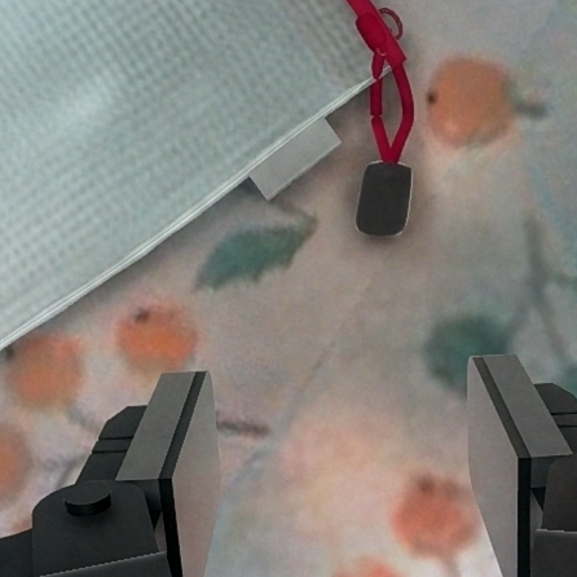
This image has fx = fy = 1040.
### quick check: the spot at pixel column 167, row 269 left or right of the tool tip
Left!

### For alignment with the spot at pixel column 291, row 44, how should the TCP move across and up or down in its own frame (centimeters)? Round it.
Shift 1 centimeter to the left and 5 centimeters up.

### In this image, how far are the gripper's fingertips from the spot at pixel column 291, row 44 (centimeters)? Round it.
It's 14 centimeters.

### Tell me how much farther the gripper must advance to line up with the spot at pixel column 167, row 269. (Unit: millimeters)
114 millimeters along the approach axis.

